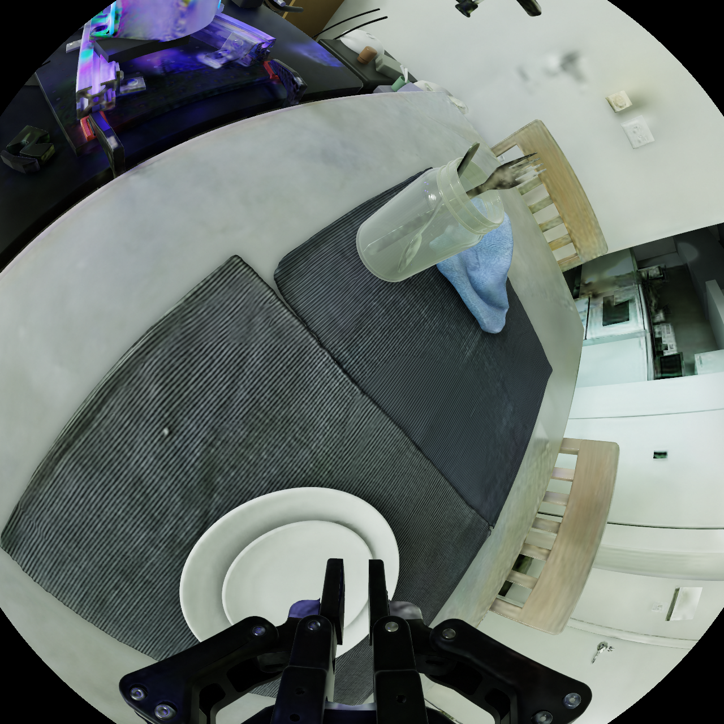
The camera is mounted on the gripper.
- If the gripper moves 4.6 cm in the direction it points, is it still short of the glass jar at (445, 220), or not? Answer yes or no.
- yes
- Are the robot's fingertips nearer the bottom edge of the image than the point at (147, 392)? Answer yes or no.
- Yes.
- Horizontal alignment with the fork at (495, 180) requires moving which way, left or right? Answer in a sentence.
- I'd say right.
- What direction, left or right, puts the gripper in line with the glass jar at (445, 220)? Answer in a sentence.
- It's right for the glass jar at (445, 220).
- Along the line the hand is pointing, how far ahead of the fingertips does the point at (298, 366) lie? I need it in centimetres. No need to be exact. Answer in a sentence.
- The point at (298, 366) is 13 cm ahead.
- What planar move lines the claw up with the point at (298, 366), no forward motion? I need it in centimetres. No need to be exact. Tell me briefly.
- Approximately 5 cm left and 9 cm up.
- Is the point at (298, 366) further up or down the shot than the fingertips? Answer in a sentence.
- In the shot, the point at (298, 366) appears further up.
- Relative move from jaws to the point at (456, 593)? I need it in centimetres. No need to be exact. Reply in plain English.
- 13 cm right, 23 cm down and 19 cm forward to reach the point at (456, 593).
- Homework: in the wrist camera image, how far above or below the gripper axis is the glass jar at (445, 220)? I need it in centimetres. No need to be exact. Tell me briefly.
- Approximately 20 cm up.
